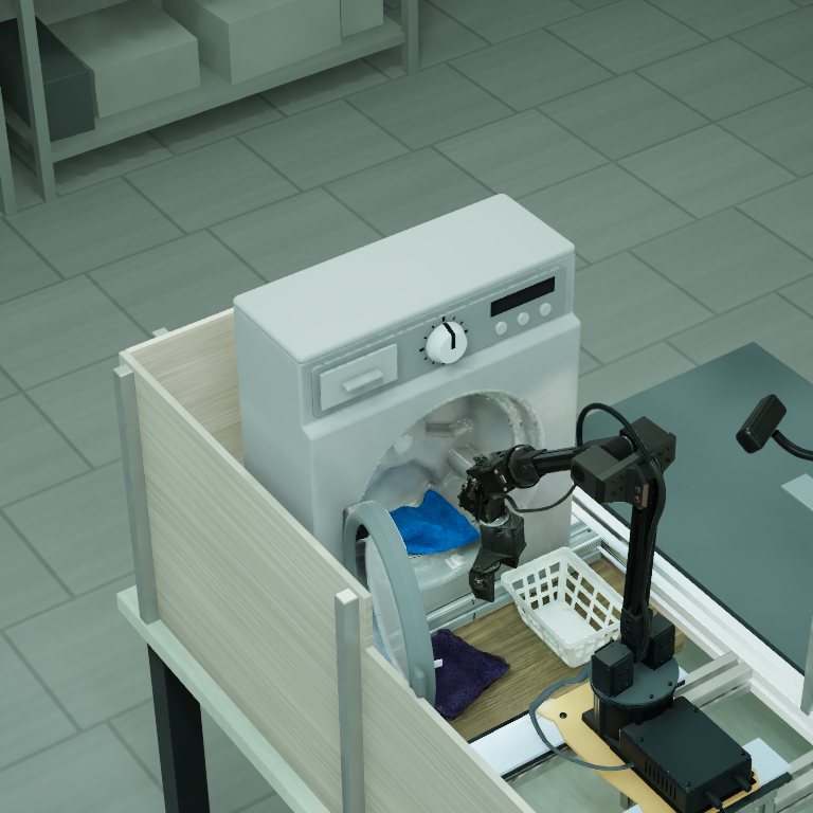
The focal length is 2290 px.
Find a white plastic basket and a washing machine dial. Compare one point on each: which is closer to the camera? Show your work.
White plastic basket: pixel (546, 618), depth ≈ 281.7 cm
Washing machine dial: pixel (448, 340), depth ≈ 253.7 cm
Comparison: 253.7 < 281.7
Closer to the camera: washing machine dial
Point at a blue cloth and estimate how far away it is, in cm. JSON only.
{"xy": [423, 520], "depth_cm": 275.4}
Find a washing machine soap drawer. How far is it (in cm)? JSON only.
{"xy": [346, 384], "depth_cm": 249.1}
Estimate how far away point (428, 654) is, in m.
2.408
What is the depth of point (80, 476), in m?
4.413
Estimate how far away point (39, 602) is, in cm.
413.1
